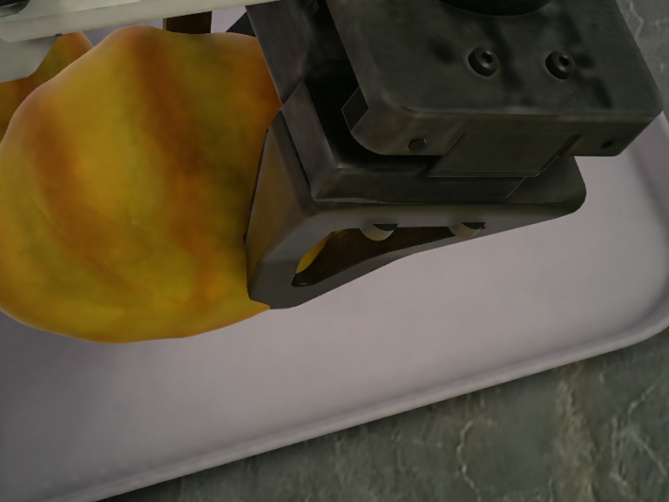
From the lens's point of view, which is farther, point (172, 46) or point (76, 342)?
point (76, 342)

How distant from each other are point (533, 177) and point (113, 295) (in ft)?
0.30

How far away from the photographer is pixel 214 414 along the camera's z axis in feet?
1.59

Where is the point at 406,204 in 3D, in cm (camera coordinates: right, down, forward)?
(1.3, -0.9, 33.1)

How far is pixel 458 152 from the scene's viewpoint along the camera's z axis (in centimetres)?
32.2

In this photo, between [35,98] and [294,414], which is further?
[294,414]

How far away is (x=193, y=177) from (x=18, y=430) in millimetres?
149

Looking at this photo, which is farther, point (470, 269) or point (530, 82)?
point (470, 269)

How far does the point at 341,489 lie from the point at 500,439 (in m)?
0.04

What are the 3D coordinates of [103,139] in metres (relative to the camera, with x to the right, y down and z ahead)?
(-0.048, -0.023, 0.371)

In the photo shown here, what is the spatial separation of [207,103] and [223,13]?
0.18 metres

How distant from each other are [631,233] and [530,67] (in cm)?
19.1

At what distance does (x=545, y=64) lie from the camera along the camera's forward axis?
0.33 m

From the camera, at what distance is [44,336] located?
0.50m

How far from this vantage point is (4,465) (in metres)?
0.48

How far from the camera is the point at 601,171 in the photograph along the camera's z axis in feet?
1.70

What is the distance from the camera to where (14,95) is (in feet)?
1.60

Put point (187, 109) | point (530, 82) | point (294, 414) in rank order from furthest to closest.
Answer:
point (294, 414), point (187, 109), point (530, 82)

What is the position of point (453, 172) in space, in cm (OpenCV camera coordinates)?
(2.2, -1.5, 32.8)

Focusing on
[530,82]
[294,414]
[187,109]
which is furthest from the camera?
[294,414]

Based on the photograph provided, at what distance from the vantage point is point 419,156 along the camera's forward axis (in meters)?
0.33

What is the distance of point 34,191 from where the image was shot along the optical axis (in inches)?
14.78

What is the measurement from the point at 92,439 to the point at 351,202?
184mm
